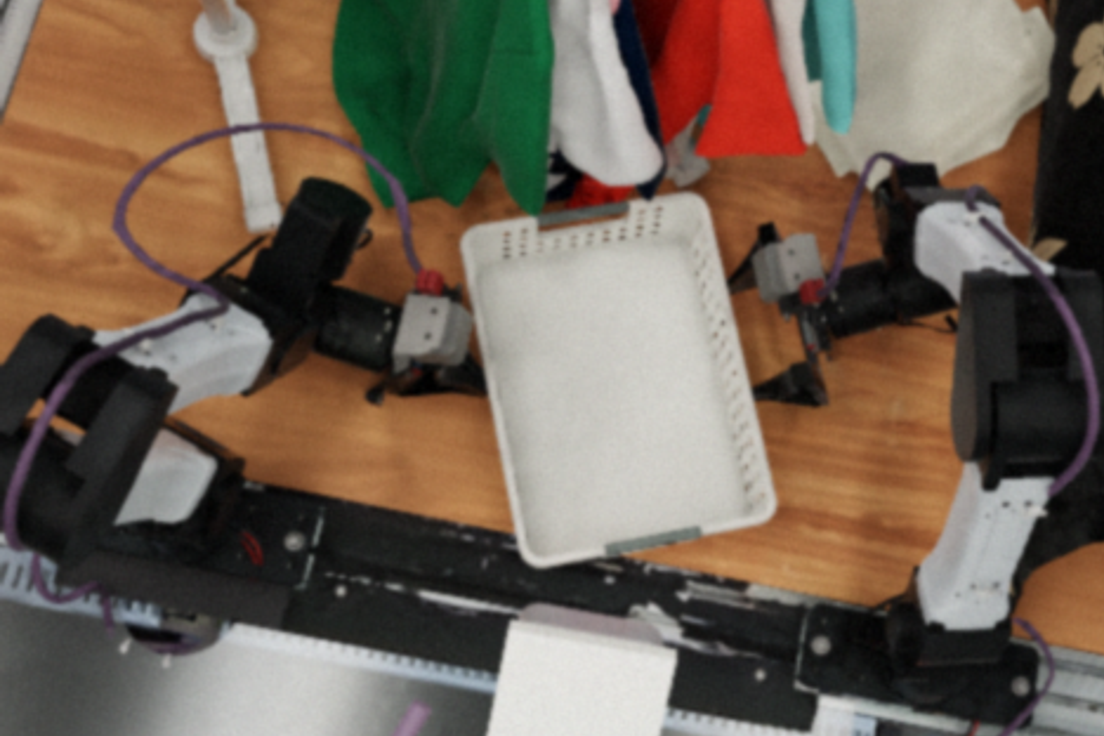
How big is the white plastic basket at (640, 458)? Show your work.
True size ~ 29.4 cm
Opposite edges: (586, 207), (651, 547)
Size in the image = sqrt((651 - 586)**2 + (547 - 207)**2) = 346 px
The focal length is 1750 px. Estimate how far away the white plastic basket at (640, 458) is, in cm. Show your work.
Distance = focal length * true size / size in the image = 1750 * 29.4 / 346 = 148.7 cm
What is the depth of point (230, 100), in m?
1.528
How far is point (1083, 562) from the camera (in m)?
1.537
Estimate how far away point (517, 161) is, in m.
1.330
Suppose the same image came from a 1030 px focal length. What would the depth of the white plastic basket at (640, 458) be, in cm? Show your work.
Distance = focal length * true size / size in the image = 1030 * 29.4 / 346 = 87.5 cm
